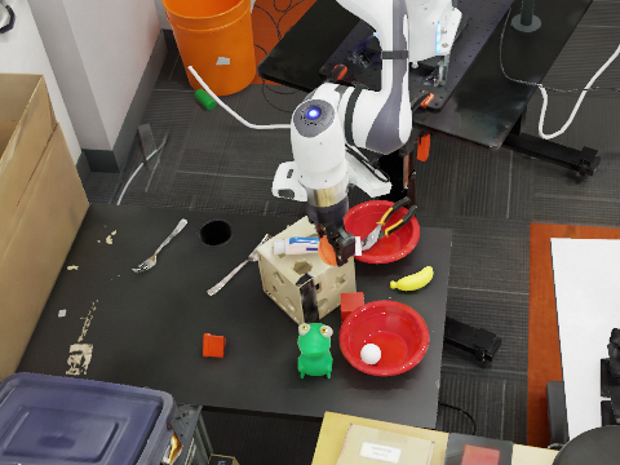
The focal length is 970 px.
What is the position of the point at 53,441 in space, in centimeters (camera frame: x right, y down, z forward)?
(-44.8, 36.5, 170.6)

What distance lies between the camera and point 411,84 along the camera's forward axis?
7.078ft

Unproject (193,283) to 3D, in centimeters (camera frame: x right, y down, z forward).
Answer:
(-25.1, 11.0, 209.1)

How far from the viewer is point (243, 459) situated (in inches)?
103.46

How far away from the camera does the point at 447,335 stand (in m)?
2.764

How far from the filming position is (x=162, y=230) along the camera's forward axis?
2197mm

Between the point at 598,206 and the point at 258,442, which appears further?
the point at 598,206

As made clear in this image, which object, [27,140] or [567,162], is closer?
[27,140]

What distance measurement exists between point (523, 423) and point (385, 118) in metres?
1.341

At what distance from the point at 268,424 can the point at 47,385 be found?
38.49 inches

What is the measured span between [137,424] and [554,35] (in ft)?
4.237

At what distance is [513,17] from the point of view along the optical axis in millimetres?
2299

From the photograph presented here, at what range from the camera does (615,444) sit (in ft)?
5.488

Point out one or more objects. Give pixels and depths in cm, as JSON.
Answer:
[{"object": "red bowl", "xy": [381, 326], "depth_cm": 196.5}, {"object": "pliers", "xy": [373, 235], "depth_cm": 209.8}]

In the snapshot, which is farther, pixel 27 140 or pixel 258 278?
pixel 258 278

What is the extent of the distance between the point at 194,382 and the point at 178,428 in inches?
6.53

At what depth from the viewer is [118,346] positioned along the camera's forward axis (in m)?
1.998

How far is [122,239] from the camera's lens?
2.189 metres
